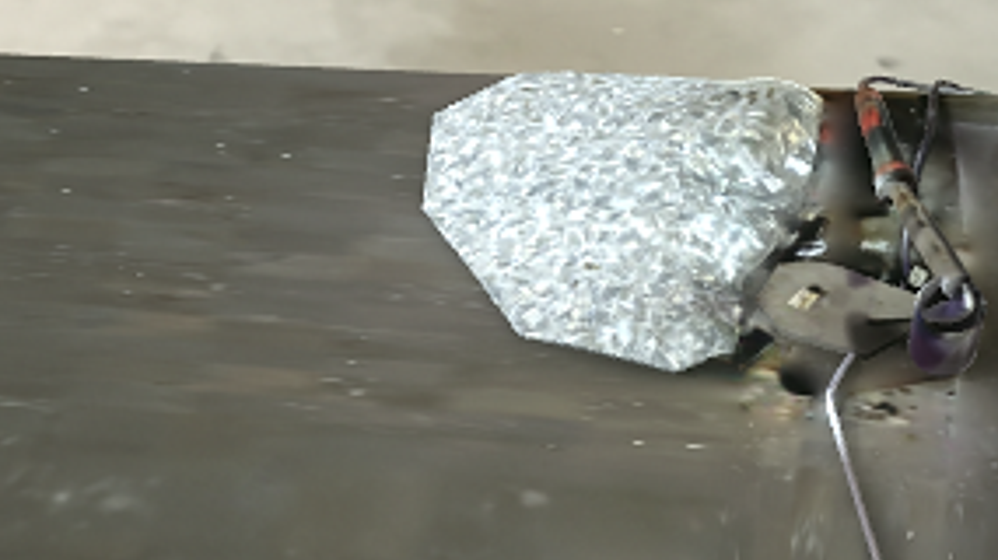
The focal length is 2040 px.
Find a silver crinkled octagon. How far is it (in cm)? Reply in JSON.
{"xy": [653, 162], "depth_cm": 150.6}
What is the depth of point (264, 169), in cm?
161.0
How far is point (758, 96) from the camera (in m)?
1.537
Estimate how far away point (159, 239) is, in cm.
157.5
